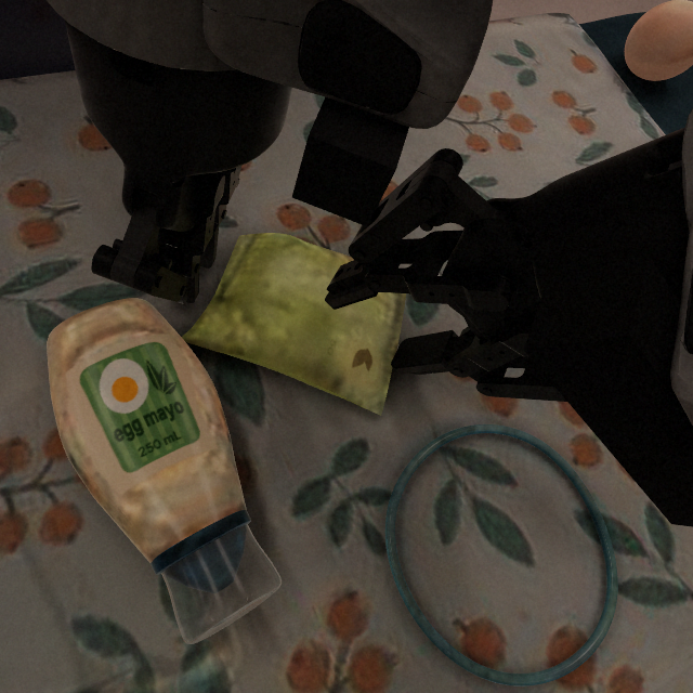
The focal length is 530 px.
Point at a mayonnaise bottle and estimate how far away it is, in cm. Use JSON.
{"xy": [119, 416], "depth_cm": 23.4}
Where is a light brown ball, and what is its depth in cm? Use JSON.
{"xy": [674, 34], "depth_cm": 44.8}
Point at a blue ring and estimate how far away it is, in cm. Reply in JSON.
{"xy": [428, 629], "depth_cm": 25.9}
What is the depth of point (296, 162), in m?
0.370
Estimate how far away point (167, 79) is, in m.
0.149
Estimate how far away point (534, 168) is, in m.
0.417
